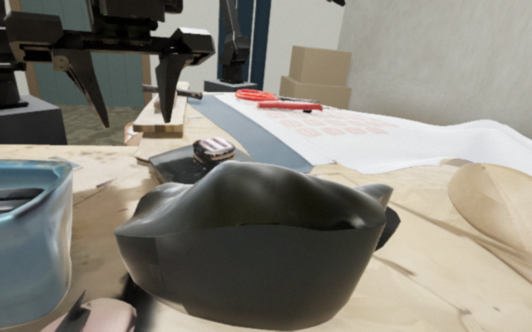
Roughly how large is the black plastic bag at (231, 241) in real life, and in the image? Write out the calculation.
Actual span ≈ 14.7 cm
Edge pixels: (123, 223), (367, 265)
Span in pixels = √((367 − 123)² + (265 − 223)²) = 248 px
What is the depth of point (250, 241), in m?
0.144
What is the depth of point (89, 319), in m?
0.180
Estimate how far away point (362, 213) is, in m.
0.157
